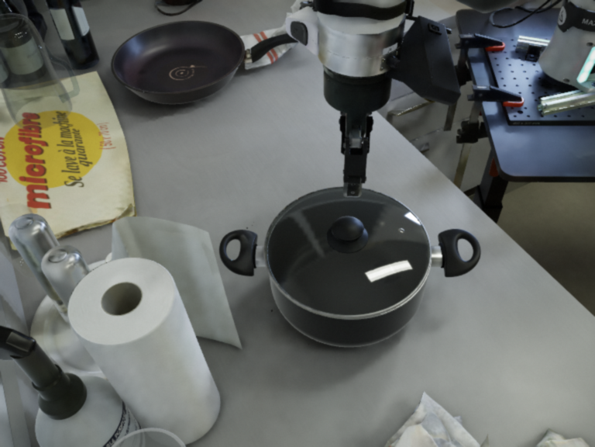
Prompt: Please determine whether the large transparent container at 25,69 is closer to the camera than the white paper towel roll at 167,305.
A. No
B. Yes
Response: A

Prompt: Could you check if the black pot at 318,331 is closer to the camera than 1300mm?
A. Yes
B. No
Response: A

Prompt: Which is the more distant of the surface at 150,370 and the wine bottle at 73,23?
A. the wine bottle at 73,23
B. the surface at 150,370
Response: A

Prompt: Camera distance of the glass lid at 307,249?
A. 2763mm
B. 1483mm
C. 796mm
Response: C

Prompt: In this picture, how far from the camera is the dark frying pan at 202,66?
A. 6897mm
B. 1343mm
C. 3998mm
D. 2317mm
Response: B

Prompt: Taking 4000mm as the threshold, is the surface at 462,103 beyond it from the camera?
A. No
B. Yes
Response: A

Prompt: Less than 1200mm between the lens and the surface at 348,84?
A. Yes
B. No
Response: A

